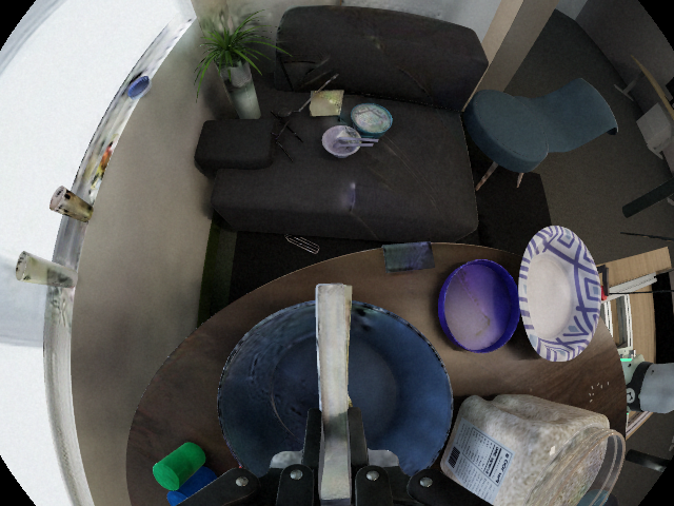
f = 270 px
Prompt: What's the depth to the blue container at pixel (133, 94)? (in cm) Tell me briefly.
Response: Close to 60 centimetres.

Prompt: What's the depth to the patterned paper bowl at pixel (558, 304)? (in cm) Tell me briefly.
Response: Close to 24 centimetres.

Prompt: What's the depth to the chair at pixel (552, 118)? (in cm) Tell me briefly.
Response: Close to 113 centimetres.

